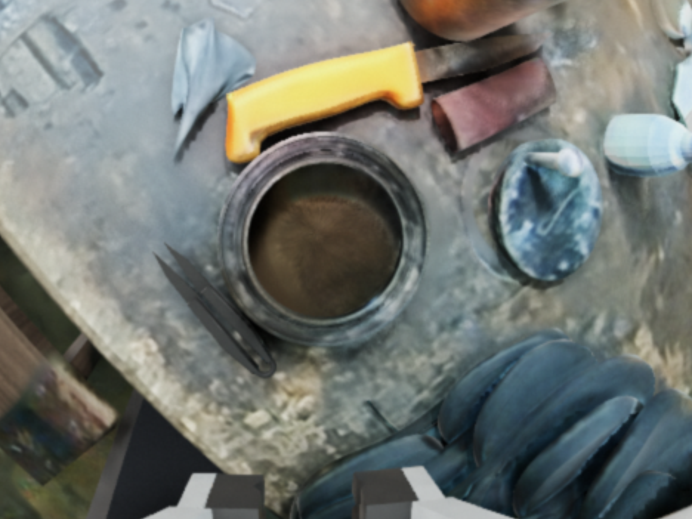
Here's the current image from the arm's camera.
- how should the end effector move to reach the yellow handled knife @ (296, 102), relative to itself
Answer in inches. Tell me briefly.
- Looks like 0.0 in left, 5.5 in up and 5.4 in forward.
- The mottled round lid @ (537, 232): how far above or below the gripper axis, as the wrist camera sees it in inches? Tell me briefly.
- Go 3.1 in up.
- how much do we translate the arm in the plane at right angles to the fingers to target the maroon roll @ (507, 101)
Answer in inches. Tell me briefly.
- Adjust 5.1 in right and 6.2 in up.
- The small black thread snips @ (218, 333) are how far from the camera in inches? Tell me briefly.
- Looks like 10.1 in.
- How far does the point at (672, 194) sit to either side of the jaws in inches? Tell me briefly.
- Looks like 13.4 in right.
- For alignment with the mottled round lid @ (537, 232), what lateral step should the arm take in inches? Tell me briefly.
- 6.3 in right.
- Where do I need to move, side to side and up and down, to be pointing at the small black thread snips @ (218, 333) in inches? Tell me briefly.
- I'd say 1.8 in left and 0.5 in up.
